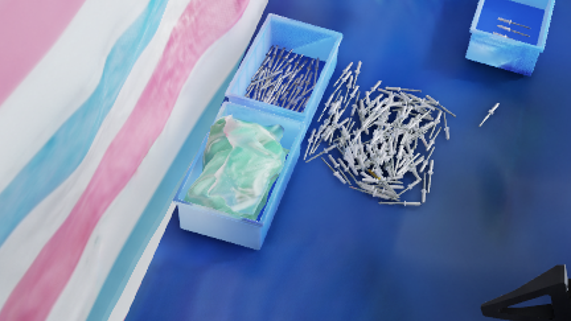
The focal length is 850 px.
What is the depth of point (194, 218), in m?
0.867
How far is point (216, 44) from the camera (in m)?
1.028
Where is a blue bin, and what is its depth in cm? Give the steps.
Location: (324, 41)
Edges: (248, 50), (325, 88)
Span in pixels = √((325 − 248)² + (88 − 50)²) = 86 px
True span ≈ 10.1 cm
Depth = focal length × true span ÷ span in pixels = 850 × 10.1 ÷ 86 = 99.8 cm
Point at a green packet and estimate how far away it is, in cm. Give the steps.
Location: (229, 132)
Edges: (206, 145), (281, 148)
Span in pixels = √((281 − 206)² + (148 − 145)²) = 75 px
True span ≈ 7.8 cm
Depth = focal length × true span ÷ span in pixels = 850 × 7.8 ÷ 75 = 88.4 cm
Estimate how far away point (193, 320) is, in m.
0.825
